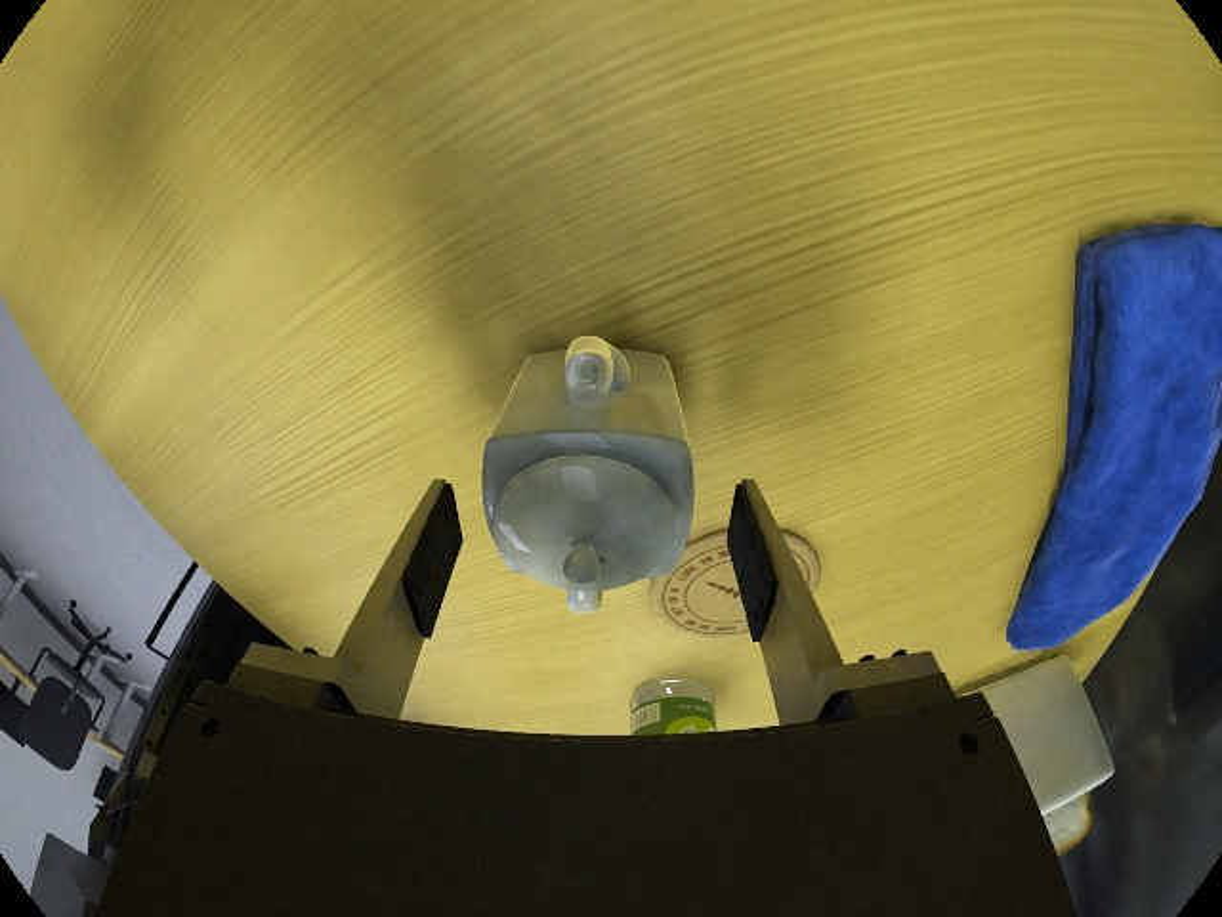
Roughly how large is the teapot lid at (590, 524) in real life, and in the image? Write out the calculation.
True span ≈ 5.4 cm
Opposite edges: (492, 524), (677, 524)
Span in pixels = 677 − 492 = 185 px
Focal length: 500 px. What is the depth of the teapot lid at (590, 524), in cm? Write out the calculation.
Distance from the camera = focal length × true span / span in pixels = 500 × 5.4 / 185 = 14.6 cm
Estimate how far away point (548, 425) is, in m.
0.138
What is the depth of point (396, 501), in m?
0.237
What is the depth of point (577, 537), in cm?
14.2
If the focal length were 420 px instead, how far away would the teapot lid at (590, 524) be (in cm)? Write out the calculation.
Distance from the camera = focal length × true span / span in pixels = 420 × 5.4 / 185 = 12.3 cm
